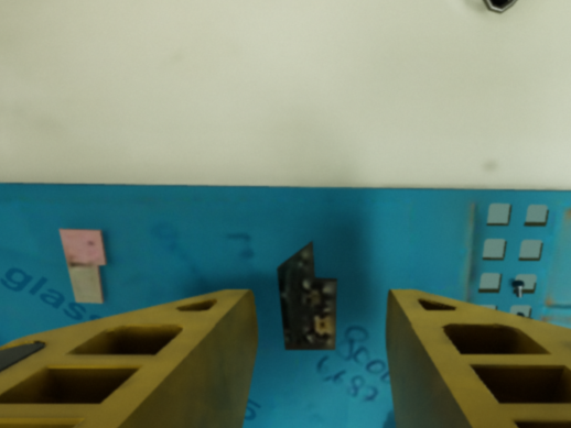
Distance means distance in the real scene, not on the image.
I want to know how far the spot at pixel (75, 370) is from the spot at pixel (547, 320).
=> 10.0cm
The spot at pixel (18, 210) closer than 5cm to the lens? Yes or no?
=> no
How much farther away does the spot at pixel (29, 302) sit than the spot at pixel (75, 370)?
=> 5.5cm
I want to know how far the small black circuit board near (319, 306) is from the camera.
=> 9.6cm
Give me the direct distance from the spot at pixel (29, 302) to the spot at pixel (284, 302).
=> 6.1cm
